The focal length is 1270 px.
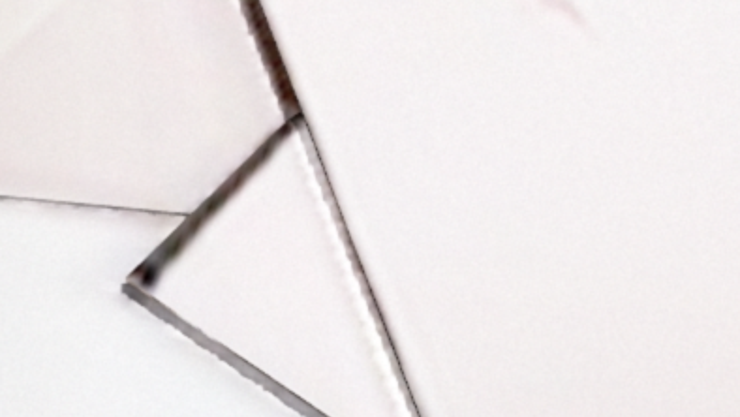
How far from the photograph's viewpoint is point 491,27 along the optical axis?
1.221ft

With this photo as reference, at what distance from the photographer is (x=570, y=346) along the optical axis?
317 mm

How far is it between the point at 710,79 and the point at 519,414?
4.83 inches

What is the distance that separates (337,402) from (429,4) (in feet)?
0.423

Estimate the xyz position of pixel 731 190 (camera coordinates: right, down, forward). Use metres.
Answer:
(0.099, -0.005, 0.346)

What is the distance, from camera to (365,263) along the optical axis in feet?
1.070

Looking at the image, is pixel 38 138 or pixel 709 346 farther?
pixel 38 138

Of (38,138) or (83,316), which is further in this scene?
(38,138)

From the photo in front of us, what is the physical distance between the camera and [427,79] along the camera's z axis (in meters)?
0.360

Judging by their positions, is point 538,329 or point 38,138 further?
point 38,138

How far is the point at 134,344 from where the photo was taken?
321mm

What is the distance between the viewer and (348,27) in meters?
0.369

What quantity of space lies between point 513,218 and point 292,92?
0.076m

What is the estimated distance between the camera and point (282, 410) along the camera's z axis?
0.312 metres

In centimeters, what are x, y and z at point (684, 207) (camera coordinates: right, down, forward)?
(8.5, 0.0, 34.2)

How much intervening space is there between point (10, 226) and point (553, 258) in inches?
5.68

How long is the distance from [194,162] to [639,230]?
12.2 cm

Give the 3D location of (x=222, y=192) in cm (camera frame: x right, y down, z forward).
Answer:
(-4.0, -0.4, 34.2)

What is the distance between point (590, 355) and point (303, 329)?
0.073m

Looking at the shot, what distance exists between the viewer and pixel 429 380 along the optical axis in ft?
1.015

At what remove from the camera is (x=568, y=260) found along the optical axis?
1.084ft
